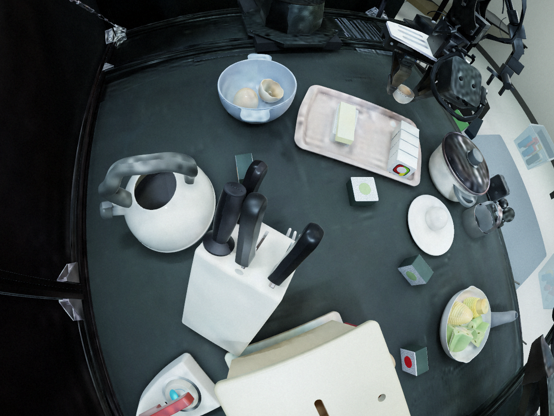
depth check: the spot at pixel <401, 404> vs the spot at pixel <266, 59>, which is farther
spot at pixel <266, 59>
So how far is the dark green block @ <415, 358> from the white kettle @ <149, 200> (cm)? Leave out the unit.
41.5
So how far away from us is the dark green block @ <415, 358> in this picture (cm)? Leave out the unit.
23.5
